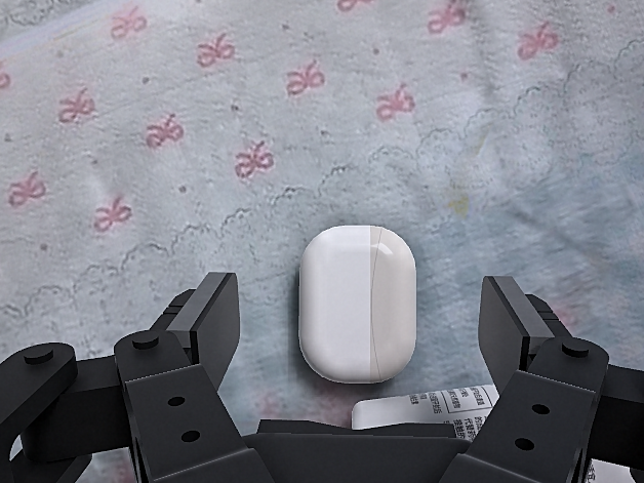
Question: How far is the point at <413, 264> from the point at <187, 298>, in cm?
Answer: 8.7

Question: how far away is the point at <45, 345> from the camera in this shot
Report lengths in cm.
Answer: 10.7

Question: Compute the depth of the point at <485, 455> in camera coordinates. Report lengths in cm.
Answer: 7.0

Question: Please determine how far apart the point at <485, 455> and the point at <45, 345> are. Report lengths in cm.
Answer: 8.3

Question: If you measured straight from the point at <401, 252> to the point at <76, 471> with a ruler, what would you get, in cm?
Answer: 12.1

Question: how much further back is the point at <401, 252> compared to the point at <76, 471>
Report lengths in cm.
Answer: 8.6

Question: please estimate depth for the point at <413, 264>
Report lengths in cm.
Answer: 19.7

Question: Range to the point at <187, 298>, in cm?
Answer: 14.2

